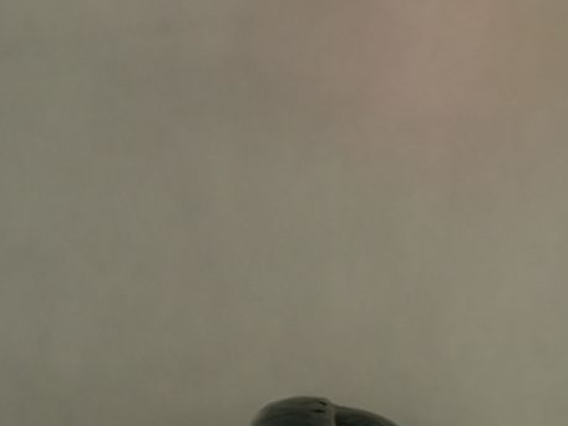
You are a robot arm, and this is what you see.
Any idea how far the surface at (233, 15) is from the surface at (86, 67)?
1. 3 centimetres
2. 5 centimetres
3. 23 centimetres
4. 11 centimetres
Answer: 2
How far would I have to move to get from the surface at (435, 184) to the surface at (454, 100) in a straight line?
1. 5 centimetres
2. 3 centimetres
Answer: 2
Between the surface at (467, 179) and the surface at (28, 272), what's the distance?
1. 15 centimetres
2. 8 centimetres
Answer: 1
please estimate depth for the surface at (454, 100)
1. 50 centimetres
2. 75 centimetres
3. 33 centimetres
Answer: 3
